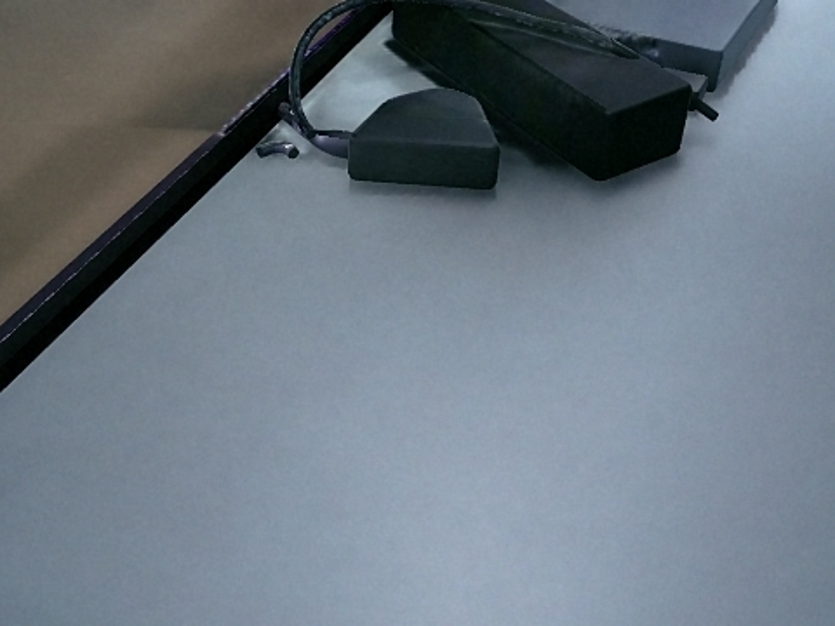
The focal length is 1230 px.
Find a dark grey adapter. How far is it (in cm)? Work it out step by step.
Pixel: (437, 136)
Opposite edges: (353, 130), (497, 141)
Size in pixels = √((497 - 353)² + (141 - 130)²) = 144 px
Physical size ≈ 7.6 cm
Distance from the camera = focal length · physical size / size in pixels = 1230 · 7.6 / 144 = 64.9 cm
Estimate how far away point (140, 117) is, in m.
0.683
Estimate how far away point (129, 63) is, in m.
0.728
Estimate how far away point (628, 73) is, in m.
0.682
